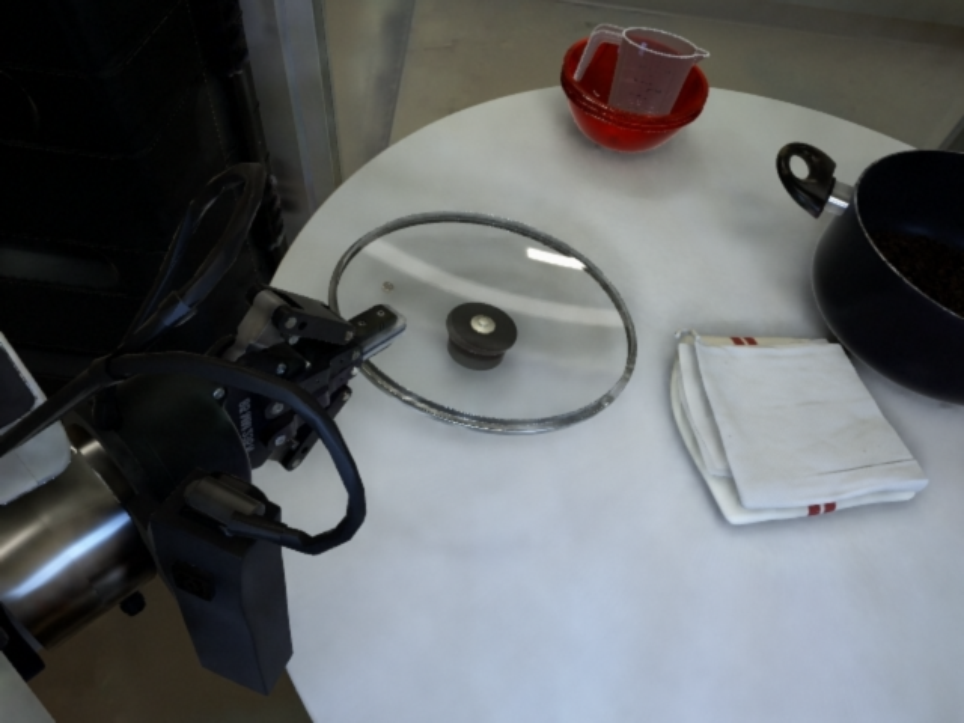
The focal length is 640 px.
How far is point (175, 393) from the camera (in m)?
0.272
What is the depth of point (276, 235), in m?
1.021
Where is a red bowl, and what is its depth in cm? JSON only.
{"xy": [600, 130], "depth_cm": 69.2}
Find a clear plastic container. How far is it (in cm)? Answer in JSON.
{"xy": [658, 83], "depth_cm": 66.9}
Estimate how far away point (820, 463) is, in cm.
48.7
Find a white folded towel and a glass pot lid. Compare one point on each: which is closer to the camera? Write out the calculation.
White folded towel: pixel (776, 461), depth ≈ 48.4 cm
Glass pot lid: pixel (565, 324), depth ≈ 53.3 cm
Comparison: 48.4 < 53.3
Answer: white folded towel
